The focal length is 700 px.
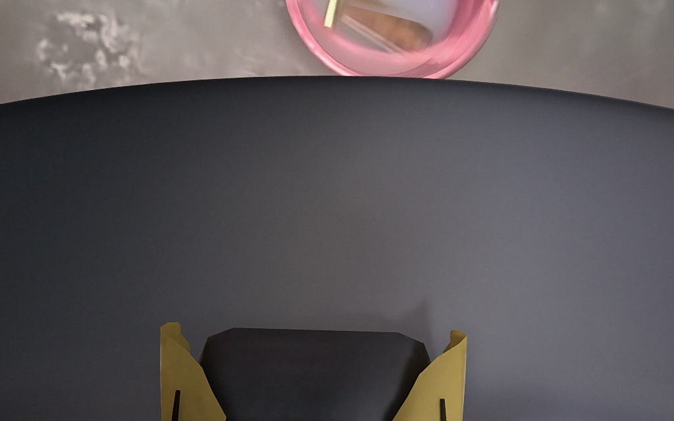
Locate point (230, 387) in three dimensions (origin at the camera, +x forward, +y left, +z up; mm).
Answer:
(144, 22, -36)

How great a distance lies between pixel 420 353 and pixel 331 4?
895mm

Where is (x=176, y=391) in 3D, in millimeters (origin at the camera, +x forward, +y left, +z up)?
(140, 32, -36)

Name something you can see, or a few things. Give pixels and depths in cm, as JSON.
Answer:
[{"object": "brown block", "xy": [413, 33], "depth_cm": 101.0}]

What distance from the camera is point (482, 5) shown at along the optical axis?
0.95 m

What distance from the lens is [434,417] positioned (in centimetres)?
13.8

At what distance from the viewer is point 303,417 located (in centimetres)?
14.3

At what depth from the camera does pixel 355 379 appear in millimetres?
144

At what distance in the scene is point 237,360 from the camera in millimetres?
147

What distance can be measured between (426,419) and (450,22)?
942 mm

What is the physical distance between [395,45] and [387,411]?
914mm

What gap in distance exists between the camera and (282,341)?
15.0cm

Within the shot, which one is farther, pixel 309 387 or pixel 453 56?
pixel 453 56

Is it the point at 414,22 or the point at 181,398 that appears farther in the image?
the point at 414,22

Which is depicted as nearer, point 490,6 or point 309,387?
point 309,387

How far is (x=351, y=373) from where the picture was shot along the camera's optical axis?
0.14m

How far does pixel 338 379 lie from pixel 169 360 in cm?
3.5

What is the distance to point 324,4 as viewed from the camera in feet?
3.26
